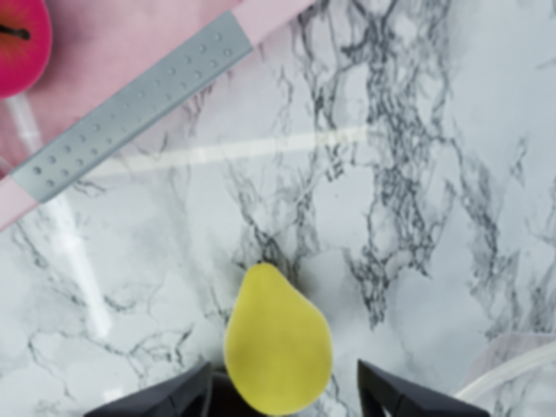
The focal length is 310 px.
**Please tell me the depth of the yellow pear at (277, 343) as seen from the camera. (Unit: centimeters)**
16.1

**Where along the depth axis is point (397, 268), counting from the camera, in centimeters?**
22.1

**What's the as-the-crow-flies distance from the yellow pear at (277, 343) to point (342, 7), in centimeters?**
18.3

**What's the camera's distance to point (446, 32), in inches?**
7.1

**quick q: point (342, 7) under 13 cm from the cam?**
Nope

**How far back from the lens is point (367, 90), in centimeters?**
18.2

